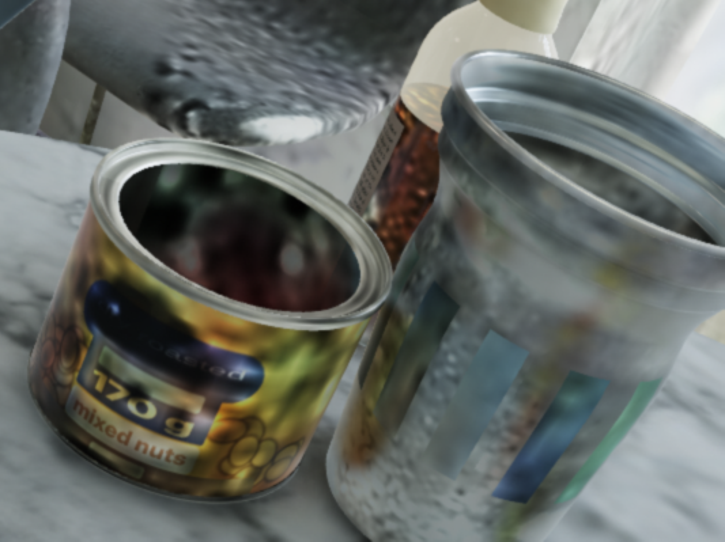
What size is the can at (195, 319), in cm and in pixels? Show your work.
Physical span ~ 7.9 cm
Edges: (68, 256), (335, 389)
Span in the image = sqrt((335 - 68)**2 + (389 - 256)**2) = 298 px
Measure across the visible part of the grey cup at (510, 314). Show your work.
Physical span ~ 7.4 cm
Edges: (393, 277), (673, 367)
Span in the image = sqrt((673 - 393)**2 + (367 - 277)**2) = 294 px
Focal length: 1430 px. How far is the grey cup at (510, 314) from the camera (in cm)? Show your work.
Depth = focal length * physical span / span in the image = 1430 * 7.4 / 294 = 36.0 cm
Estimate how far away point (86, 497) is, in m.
0.363
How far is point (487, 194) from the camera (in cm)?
33.8
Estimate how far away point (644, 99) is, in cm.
39.7
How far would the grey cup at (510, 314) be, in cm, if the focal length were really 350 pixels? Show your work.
Depth = focal length * physical span / span in the image = 350 * 7.4 / 294 = 8.8 cm
